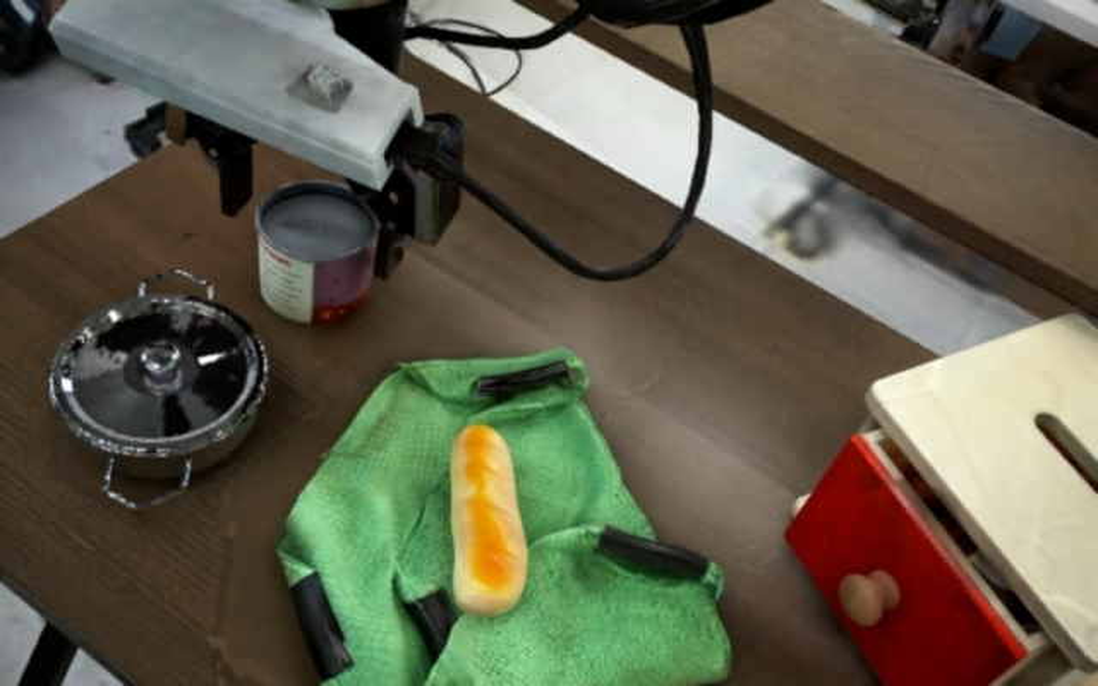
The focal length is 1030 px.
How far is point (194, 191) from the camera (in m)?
0.63
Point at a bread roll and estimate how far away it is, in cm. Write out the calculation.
Location: (491, 535)
Opposite edges: (451, 521), (519, 519)
Size in the image = sqrt((519 - 451)^2 + (521 - 519)^2) = 68 px
Actual size: about 3.2 cm
Depth = focal length * actual size / size in the image = 1030 * 3.2 / 68 = 48.5 cm
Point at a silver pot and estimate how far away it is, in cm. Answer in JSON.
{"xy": [205, 458], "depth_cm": 49.6}
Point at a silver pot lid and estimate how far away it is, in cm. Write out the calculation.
Location: (122, 390)
Opposite edges: (51, 373), (265, 373)
Size in the image = 265 - 51 = 214 px
Actual size: about 9.7 cm
Depth = focal length * actual size / size in the image = 1030 * 9.7 / 214 = 46.7 cm
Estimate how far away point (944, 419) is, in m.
0.47
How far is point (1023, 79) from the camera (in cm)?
167.1
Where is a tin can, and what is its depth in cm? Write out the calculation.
Location: (314, 264)
Opposite edges: (317, 180), (317, 324)
Size in the image = 324 - 180 = 144 px
Actual size: about 8.0 cm
Depth = focal length * actual size / size in the image = 1030 * 8.0 / 144 = 57.2 cm
